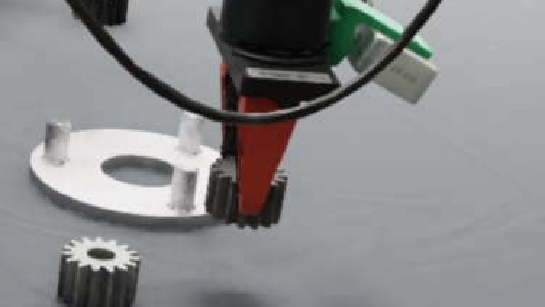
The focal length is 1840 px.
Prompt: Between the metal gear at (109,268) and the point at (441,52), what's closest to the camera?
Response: metal gear at (109,268)

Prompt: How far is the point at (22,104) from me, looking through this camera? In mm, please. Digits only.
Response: 1240

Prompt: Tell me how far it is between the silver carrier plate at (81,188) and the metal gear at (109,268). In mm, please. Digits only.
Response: 147

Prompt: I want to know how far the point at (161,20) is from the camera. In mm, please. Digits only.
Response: 1462

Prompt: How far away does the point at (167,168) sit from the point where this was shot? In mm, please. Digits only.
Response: 1162

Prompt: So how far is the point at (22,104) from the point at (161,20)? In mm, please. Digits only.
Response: 247

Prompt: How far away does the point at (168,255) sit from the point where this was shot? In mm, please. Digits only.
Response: 1049

